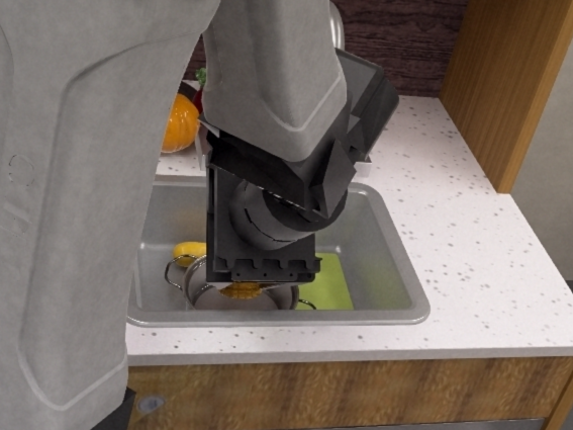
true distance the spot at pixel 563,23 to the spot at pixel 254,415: 43.0 cm
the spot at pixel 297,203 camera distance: 50.6 cm
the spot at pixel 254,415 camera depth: 71.1 cm
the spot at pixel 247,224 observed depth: 61.6 cm
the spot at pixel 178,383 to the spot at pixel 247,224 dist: 14.1 cm
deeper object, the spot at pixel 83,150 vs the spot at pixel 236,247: the spot at pixel 236,247
